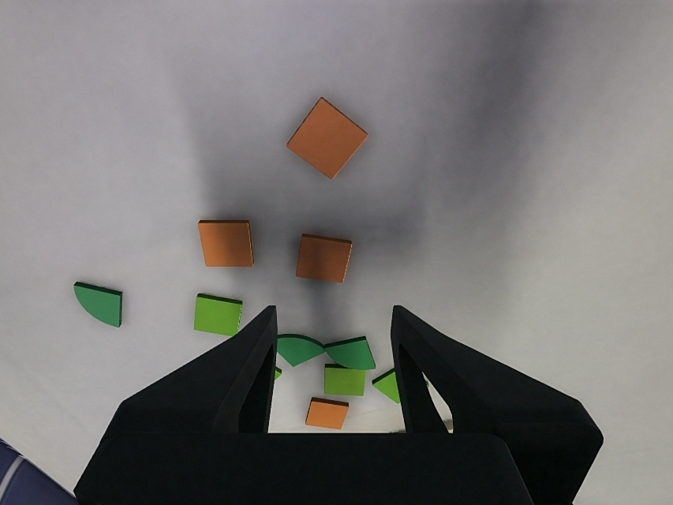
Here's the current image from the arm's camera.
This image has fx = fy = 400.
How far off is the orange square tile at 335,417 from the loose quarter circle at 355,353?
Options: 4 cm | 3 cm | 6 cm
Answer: 6 cm
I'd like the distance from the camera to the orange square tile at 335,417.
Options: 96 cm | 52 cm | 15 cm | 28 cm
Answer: 28 cm
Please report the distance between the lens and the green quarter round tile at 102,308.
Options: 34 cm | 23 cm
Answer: 23 cm
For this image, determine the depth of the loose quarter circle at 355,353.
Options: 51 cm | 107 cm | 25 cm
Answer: 25 cm
